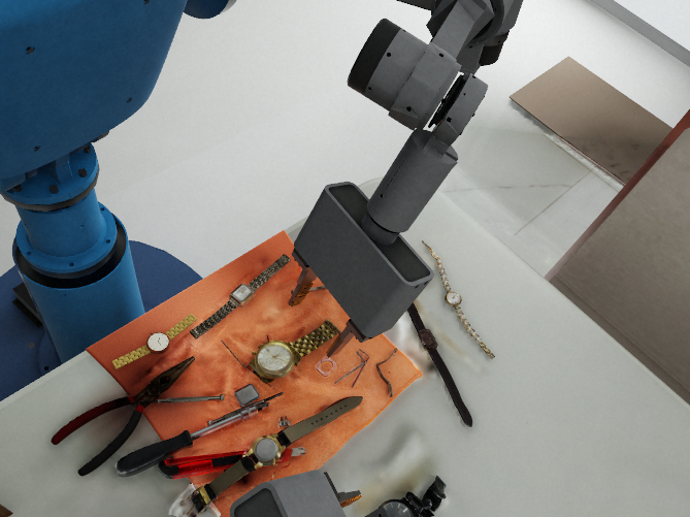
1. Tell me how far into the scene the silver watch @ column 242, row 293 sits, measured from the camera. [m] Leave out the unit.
0.725
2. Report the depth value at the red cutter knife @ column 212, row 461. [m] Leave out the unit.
0.600
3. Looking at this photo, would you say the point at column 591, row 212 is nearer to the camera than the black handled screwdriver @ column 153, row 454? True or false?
false
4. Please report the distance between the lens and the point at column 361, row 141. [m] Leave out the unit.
2.052
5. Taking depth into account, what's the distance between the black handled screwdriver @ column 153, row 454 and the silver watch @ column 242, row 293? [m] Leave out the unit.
0.221
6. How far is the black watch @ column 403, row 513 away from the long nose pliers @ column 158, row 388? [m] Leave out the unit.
0.298
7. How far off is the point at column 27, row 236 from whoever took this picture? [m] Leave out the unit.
0.815
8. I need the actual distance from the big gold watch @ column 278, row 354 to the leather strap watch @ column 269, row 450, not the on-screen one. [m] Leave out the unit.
0.111
